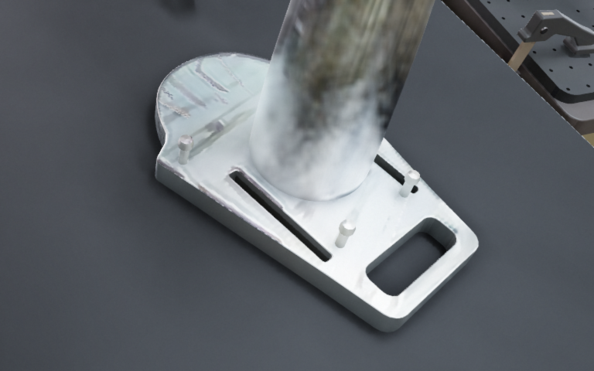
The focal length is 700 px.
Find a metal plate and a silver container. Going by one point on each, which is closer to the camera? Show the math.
Metal plate: at (198, 151), depth ~ 53.4 cm
Silver container: at (298, 121), depth ~ 47.3 cm
Comparison: 47.3 < 53.4
Closer to the camera: silver container
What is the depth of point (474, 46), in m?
0.75
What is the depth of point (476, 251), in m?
0.56
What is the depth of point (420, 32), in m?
0.44
